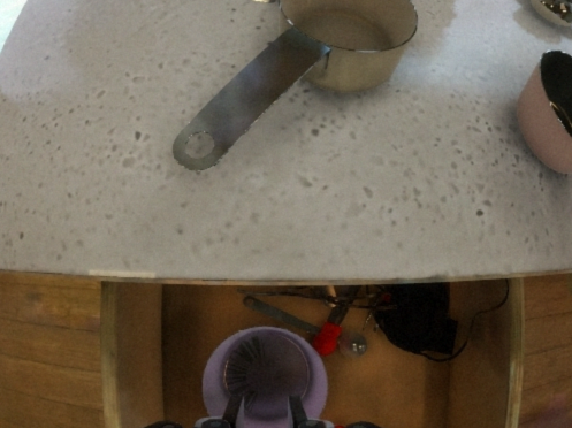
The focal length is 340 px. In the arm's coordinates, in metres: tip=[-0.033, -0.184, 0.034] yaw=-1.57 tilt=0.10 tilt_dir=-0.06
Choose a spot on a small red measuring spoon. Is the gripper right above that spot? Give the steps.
Small red measuring spoon: at (329, 335)
Going straight down, the gripper lands at: (267, 378)
Offset right in the image ~ 0.048 m
Offset up in the image ~ 0.035 m
Image right, in the arm's axes = (cos(yaw), sin(yaw)) = (cos(-1.57), sin(-1.57)) = (0.001, -1.000)
Image up, in the arm's axes = (-sin(yaw), cos(yaw)) = (1.000, 0.001)
Move = offset right * image right + offset up * image up = 0.048 * (0.001, -1.000) + 0.035 * (1.000, 0.001) = (0.035, -0.048) m
Goal = tip + move = (-0.033, -0.184) + (0.035, -0.048) = (0.002, -0.232) m
Distance to move = sqrt(0.035**2 + (-0.048)**2) = 0.059 m
Lined up (within 0.02 m)? 0.059 >= 0.02, so no
